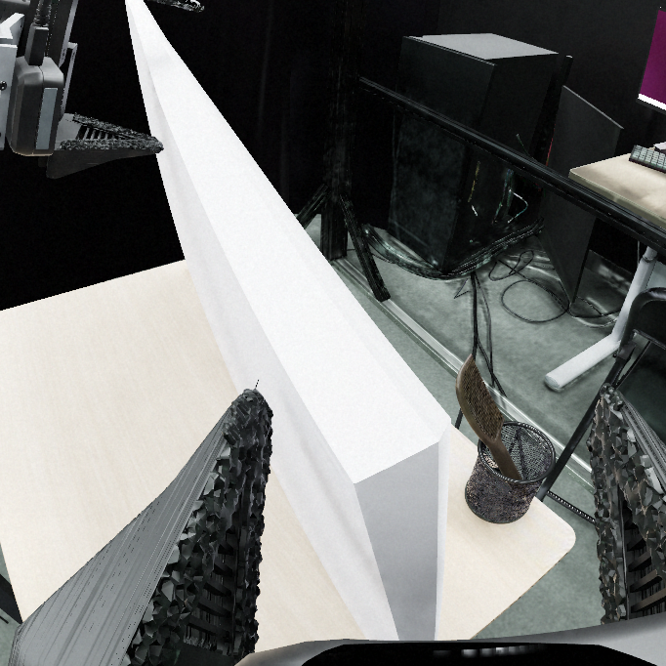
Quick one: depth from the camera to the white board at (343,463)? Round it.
8cm
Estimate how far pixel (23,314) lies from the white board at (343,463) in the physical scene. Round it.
92cm
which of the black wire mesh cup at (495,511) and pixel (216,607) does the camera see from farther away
the black wire mesh cup at (495,511)
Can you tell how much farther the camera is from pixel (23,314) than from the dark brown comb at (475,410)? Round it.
29cm
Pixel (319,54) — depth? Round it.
175cm
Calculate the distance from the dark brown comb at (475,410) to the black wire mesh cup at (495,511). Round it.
14cm
